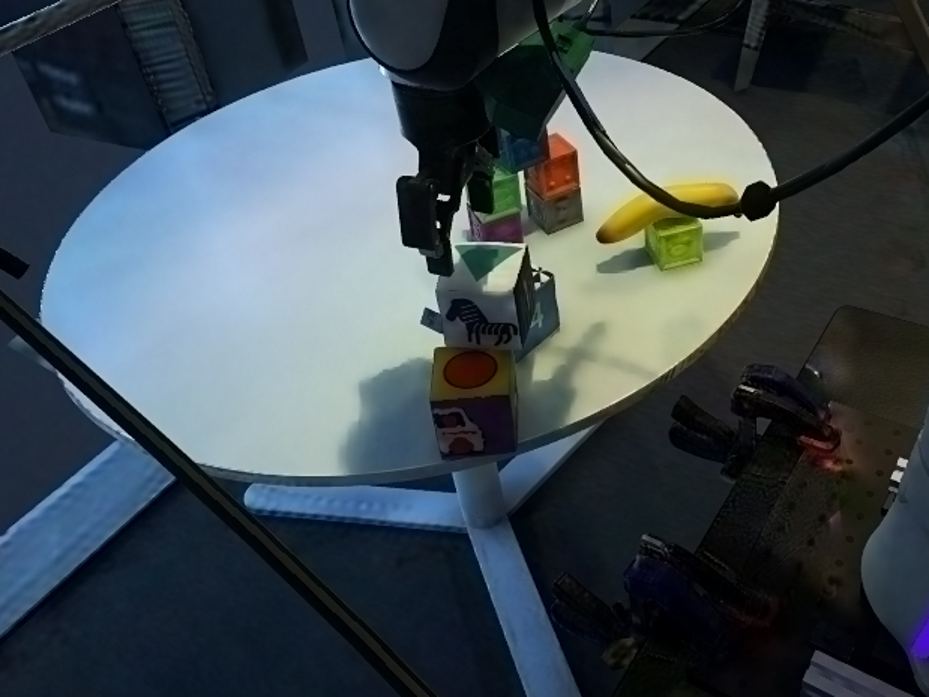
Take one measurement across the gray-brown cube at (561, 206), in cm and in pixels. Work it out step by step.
Real size ≈ 7.1 cm
Edge pixels: (528, 210), (581, 205)
Size in the image = √((581 - 528)² + (210 - 205)²) = 53 px
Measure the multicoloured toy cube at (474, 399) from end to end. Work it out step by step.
Real size ≈ 10.4 cm
Edge pixels: (474, 348), (474, 456)
Size in the image = 456 - 348 = 108 px
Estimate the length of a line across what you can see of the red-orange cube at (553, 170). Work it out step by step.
Real size ≈ 7.5 cm
Edge pixels: (535, 191), (574, 148)
Size in the image = √((574 - 535)² + (191 - 148)²) = 58 px
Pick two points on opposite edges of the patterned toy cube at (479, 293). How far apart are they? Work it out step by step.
Real size ≈ 10.4 cm
Edge pixels: (476, 348), (482, 241)
Size in the image = √((482 - 476)² + (348 - 241)²) = 107 px
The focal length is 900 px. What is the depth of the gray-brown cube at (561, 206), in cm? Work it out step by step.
Distance from the camera = focal length · real size / size in the image = 900 · 7.1 / 53 = 120.6 cm
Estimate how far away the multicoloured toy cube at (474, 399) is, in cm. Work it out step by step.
Distance from the camera = focal length · real size / size in the image = 900 · 10.4 / 108 = 86.7 cm
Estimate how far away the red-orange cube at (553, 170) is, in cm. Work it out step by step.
Distance from the camera = focal length · real size / size in the image = 900 · 7.5 / 58 = 116.4 cm
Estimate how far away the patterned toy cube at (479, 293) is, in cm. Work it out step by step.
Distance from the camera = focal length · real size / size in the image = 900 · 10.4 / 107 = 87.5 cm
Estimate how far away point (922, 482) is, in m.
0.564
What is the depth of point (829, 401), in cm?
85.0
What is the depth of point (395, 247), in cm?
117.4
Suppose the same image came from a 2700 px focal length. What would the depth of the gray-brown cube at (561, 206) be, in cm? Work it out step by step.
Distance from the camera = focal length · real size / size in the image = 2700 · 7.1 / 53 = 361.7 cm
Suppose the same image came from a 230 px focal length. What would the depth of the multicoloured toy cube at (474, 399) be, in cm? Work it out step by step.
Distance from the camera = focal length · real size / size in the image = 230 · 10.4 / 108 = 22.1 cm
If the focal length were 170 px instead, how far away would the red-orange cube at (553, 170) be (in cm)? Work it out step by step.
Distance from the camera = focal length · real size / size in the image = 170 · 7.5 / 58 = 22.0 cm
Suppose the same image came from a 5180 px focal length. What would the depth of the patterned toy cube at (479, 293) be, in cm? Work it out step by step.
Distance from the camera = focal length · real size / size in the image = 5180 · 10.4 / 107 = 503.5 cm
